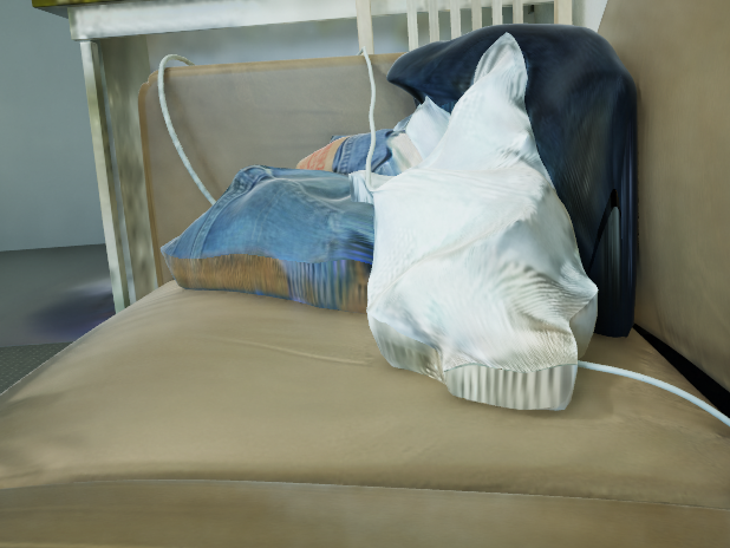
Farther one, the white cloth near (470, 304) or the wooden chair near (364, 34)?
The wooden chair.
Farther one, pixel (2, 520) or pixel (44, 475)?
Pixel (44, 475).
Farther one, pixel (715, 248) or pixel (473, 528)?
Pixel (715, 248).
Farther one, pixel (359, 532) or pixel (585, 162)?
Pixel (585, 162).
what's the real distance the white cloth near (470, 304) to the wooden chair near (364, 34)
Report lengths in cm.
132.0 cm.
Estimate depth: pixel (686, 125). Report lengths in cm.
54.2 cm.
Measure pixel (44, 475) to pixel (2, 520), straight line. Report lengths in cm.
10.2 cm.
